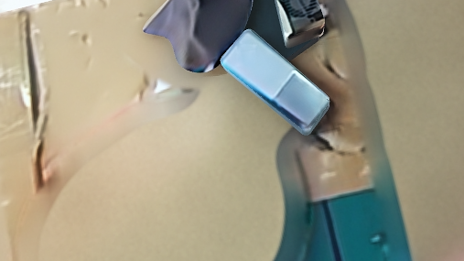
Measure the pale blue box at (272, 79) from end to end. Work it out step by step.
Real size: about 12.9 cm
Endpoints: (232, 44), (319, 120)
Size in pixels = sqrt((319 - 232)^2 + (120 - 44)^2) = 116 px
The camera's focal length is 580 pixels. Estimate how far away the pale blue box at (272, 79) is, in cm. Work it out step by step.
Depth = focal length * real size / size in pixels = 580 * 12.9 / 116 = 64.5 cm
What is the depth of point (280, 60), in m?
0.65
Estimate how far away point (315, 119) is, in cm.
64.1
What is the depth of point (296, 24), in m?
0.65
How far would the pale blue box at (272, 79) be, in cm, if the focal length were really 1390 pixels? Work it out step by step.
Depth = focal length * real size / size in pixels = 1390 * 12.9 / 116 = 154.6 cm
